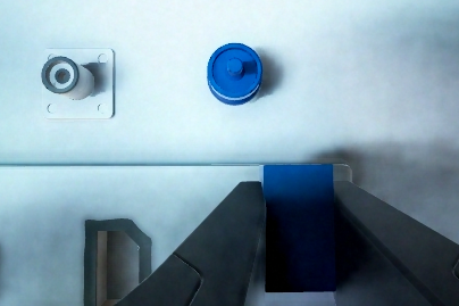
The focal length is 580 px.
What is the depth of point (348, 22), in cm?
14.7
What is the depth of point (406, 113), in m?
0.146
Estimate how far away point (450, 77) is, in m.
0.147
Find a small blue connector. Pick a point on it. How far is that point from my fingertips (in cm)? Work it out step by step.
Where the fingertips would meet: pixel (285, 207), depth ≈ 10.9 cm
Small blue connector: pixel (228, 84), depth ≈ 13.3 cm
Forward = object depth − fingertip depth = 13.3 − 10.9 = 2.4 cm
Right of the fingertips ≈ -1.1 cm
Down from the fingertips ≈ -2.5 cm
Distance = √(forward² + right² + down²) = √(2.4² + (-1.1)² + (-2.5)²) = 3.6 cm
